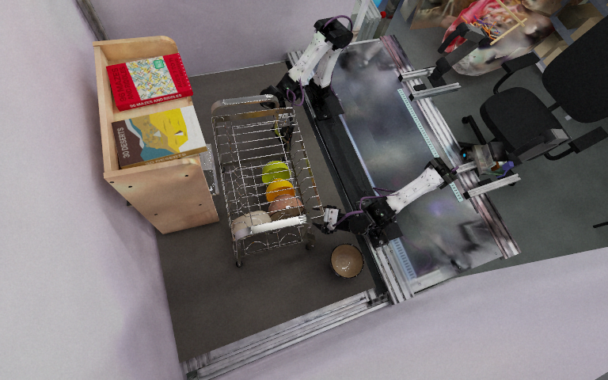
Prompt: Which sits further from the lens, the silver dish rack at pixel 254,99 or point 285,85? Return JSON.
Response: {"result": "point 285,85"}

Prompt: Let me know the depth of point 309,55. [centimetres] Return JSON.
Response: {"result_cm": 107.7}

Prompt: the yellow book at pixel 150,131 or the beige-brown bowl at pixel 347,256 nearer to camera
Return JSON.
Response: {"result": "yellow book"}

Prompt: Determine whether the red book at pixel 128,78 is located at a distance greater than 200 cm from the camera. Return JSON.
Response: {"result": false}

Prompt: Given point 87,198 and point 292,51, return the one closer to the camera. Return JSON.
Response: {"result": "point 87,198"}

